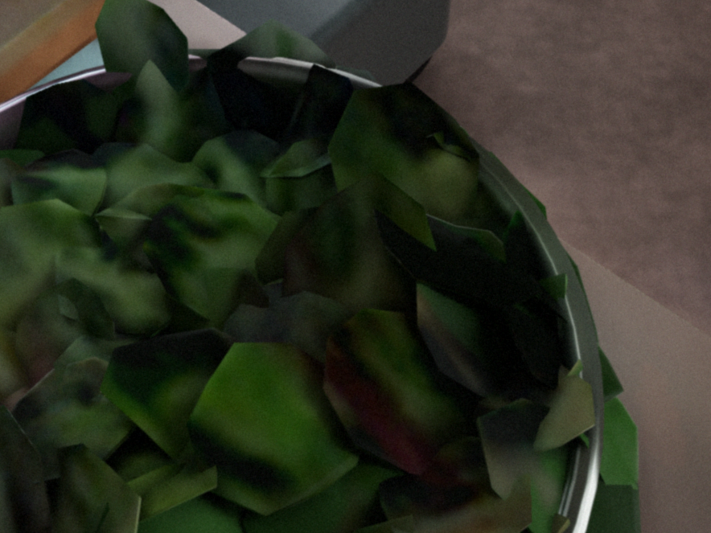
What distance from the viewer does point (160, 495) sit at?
0.152 m

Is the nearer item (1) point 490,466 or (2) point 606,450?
(1) point 490,466

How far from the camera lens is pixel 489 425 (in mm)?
176

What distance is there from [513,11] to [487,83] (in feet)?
0.492

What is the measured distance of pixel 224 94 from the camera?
0.799 ft

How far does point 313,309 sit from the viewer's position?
0.196 m

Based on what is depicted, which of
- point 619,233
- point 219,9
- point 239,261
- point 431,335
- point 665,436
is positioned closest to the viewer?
point 431,335

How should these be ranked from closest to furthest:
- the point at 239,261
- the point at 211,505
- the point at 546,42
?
the point at 211,505 → the point at 239,261 → the point at 546,42

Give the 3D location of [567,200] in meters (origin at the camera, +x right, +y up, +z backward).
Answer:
(0.280, 0.087, -1.187)

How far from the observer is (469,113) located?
49.75 inches

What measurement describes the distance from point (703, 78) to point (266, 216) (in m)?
1.211

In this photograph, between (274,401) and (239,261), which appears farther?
(239,261)

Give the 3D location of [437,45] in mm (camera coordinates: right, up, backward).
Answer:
(112, 300, -1222)

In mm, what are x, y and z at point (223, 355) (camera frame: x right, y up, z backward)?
(-27, -18, -186)

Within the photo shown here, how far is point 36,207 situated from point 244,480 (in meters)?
0.099

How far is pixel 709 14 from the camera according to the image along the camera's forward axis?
1.355m

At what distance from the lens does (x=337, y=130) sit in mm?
225

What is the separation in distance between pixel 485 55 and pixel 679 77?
0.278 meters

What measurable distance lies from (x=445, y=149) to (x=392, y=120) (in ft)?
0.050

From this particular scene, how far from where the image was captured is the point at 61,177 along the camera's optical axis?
232mm

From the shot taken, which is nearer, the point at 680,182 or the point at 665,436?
the point at 665,436

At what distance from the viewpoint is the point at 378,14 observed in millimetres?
1042

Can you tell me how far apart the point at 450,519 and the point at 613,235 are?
1045mm
